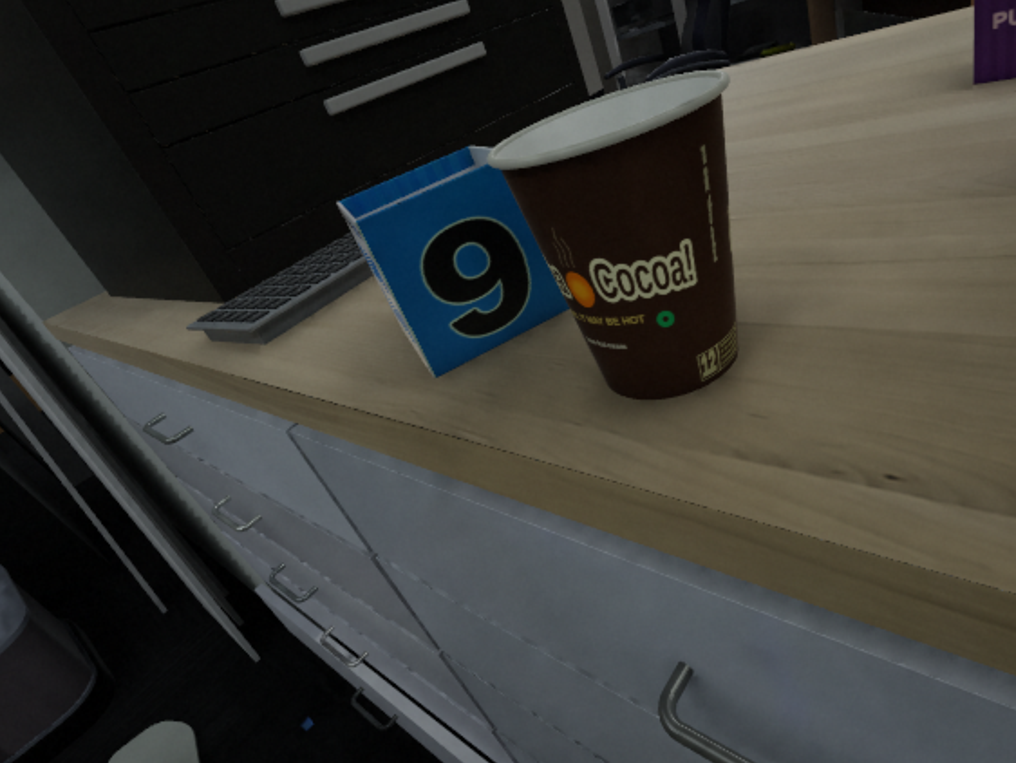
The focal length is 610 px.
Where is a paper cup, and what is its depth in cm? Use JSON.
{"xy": [604, 205], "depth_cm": 19.8}
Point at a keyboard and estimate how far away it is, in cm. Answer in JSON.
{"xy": [275, 308], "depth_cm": 48.5}
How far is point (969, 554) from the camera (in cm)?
15.1
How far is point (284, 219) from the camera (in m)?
0.685
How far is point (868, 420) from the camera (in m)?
0.201
